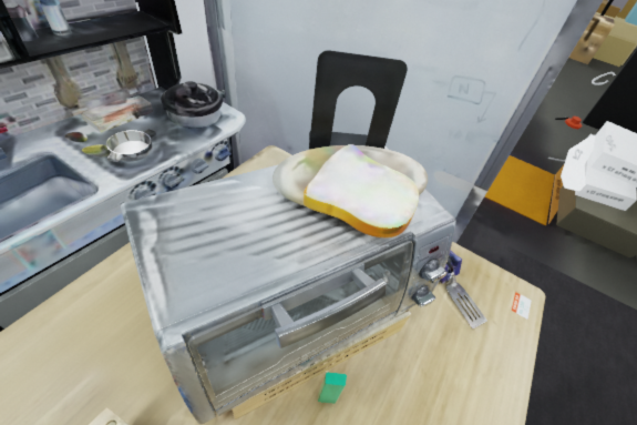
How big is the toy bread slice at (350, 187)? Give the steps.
Actual size ≈ 13.5 cm
Edge pixels: (319, 169), (409, 222)
Size in pixels = √((409 - 319)² + (222 - 169)²) = 104 px
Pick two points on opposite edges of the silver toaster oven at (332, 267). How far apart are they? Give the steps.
Actual size ≈ 38.6 cm
Edge pixels: (149, 317), (454, 235)
Size in pixels = √((454 - 149)² + (317 - 235)²) = 316 px
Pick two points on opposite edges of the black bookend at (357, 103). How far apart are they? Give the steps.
Actual size ≈ 11.8 cm
Edge pixels: (313, 99), (396, 108)
Size in pixels = √((396 - 313)² + (108 - 99)²) = 83 px
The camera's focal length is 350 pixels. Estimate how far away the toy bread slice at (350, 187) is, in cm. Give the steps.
Distance = focal length · actual size / size in pixels = 350 · 13.5 / 104 = 45.4 cm
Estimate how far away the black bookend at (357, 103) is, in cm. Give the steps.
Distance = focal length · actual size / size in pixels = 350 · 11.8 / 83 = 49.8 cm
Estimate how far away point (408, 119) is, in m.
1.186
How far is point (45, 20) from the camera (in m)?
0.708
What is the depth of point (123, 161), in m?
0.762
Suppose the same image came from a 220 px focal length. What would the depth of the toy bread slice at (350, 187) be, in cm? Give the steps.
Distance = focal length · actual size / size in pixels = 220 · 13.5 / 104 = 28.6 cm
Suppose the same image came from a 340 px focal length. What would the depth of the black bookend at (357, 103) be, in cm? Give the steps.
Distance = focal length · actual size / size in pixels = 340 · 11.8 / 83 = 48.3 cm
